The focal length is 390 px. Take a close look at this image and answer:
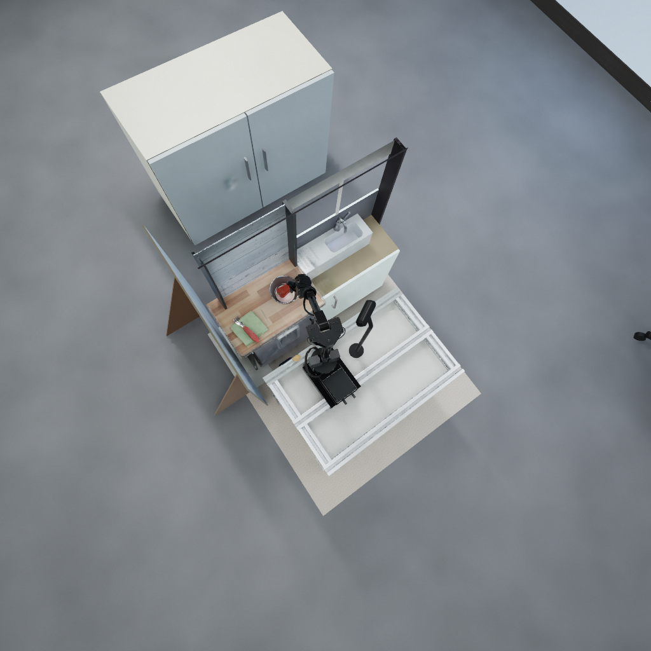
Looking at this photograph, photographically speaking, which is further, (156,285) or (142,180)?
(142,180)

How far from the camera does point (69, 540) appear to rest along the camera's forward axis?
1725 millimetres

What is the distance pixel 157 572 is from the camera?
171.0 cm

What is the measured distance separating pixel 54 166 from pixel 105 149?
0.30 metres

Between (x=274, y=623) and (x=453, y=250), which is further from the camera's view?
(x=453, y=250)

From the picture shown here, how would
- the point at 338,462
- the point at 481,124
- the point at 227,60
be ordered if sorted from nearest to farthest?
the point at 338,462, the point at 227,60, the point at 481,124

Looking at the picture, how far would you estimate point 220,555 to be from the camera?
5.715 ft

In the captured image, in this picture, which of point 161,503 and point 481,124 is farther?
point 481,124

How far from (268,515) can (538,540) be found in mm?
1278

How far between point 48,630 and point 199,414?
1.04m

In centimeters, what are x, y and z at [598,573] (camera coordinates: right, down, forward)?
(127.5, 115.6, 181.0)

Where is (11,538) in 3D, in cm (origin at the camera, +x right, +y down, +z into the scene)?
(-138.8, 94.3, 171.5)

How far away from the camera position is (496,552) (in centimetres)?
181.0

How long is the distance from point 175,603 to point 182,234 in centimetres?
178.9

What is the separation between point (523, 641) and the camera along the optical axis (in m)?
1.72

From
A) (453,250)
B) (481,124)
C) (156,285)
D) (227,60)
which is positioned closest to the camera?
(227,60)

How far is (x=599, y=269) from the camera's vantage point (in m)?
2.26

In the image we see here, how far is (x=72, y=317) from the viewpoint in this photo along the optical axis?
200.6cm

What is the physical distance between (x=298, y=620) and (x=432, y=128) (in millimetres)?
2782

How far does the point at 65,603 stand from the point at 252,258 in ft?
5.52

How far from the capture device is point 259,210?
2.24 m

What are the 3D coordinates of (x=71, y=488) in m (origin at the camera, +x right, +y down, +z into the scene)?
(-1.169, 0.750, 1.784)

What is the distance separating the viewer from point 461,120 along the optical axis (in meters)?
2.51
